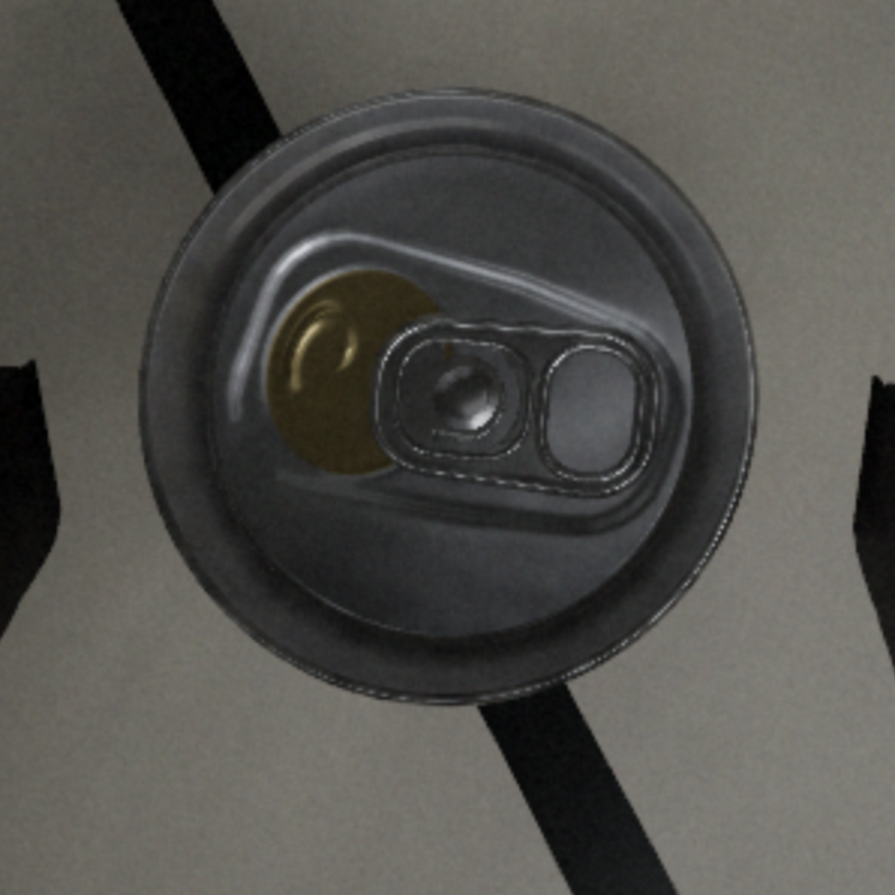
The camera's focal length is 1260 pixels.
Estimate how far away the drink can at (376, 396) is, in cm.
11.2
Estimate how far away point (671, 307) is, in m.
0.116
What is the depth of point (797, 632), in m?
0.260
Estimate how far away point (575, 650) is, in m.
0.111
